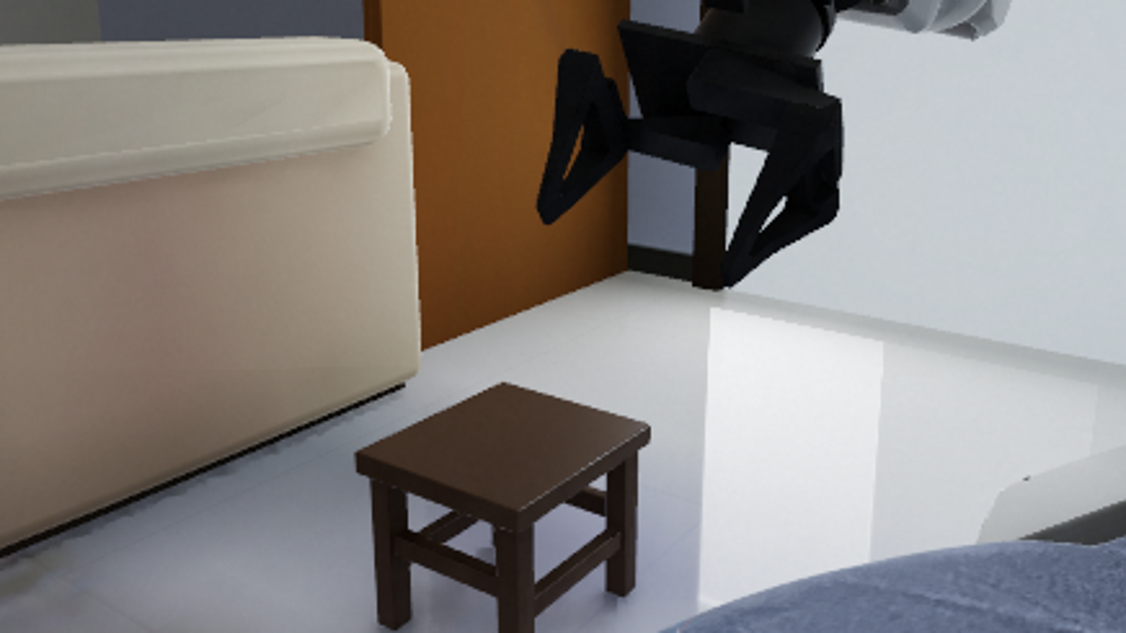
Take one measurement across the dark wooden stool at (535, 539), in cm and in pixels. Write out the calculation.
Physical size ≈ 42.0 cm
Edge pixels: (372, 522), (637, 550)
Size in pixels = √((637 - 372)² + (550 - 522)²) = 266 px
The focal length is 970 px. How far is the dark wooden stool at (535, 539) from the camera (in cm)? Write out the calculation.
Distance = focal length · physical size / size in pixels = 970 · 42.0 / 266 = 153.2 cm
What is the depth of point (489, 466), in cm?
138.9
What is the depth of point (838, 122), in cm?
41.3
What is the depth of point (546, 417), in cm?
155.7
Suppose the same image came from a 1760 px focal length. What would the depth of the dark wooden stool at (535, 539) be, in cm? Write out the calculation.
Distance = focal length · physical size / size in pixels = 1760 · 42.0 / 266 = 277.9 cm
